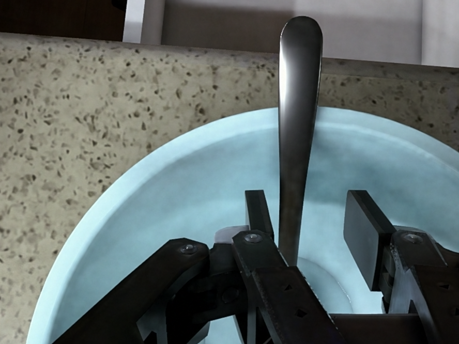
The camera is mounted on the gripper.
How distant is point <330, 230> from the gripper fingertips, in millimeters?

46 millimeters

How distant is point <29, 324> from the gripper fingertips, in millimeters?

150 millimeters

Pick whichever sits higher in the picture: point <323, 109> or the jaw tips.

point <323, 109>

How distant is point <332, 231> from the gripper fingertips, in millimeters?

47 millimeters

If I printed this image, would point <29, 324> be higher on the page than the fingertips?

no

